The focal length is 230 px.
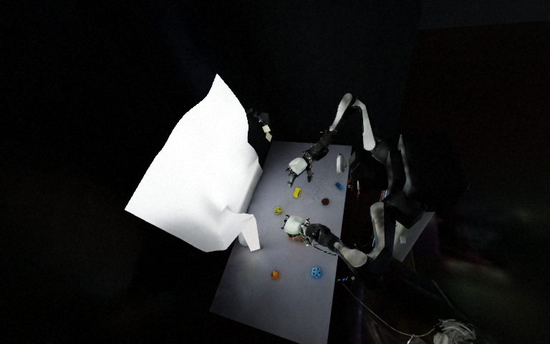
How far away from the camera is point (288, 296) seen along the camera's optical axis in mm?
1146

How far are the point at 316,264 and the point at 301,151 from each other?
0.796 meters

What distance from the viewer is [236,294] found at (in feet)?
3.943

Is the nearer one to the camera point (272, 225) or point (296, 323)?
point (296, 323)

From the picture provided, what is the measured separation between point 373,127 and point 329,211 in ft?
1.805

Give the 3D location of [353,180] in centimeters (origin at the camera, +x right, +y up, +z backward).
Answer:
(34.3, -3.9, -99.4)

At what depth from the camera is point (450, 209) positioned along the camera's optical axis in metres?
0.857

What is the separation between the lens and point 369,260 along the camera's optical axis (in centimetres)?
66.9

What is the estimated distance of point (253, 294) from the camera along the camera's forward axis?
1.185 metres

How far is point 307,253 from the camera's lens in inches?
49.12

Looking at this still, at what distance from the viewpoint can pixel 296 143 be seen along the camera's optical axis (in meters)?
1.736

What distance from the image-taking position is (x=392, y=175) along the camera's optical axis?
885mm

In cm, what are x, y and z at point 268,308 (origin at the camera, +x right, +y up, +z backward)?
(-3.4, -67.9, -113.3)

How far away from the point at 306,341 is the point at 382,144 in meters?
0.948

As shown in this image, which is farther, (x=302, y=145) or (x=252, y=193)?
(x=302, y=145)

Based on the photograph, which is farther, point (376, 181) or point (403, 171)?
point (376, 181)

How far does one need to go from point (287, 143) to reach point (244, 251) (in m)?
0.852

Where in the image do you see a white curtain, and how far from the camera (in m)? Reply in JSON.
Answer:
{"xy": [252, 178], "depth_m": 1.493}
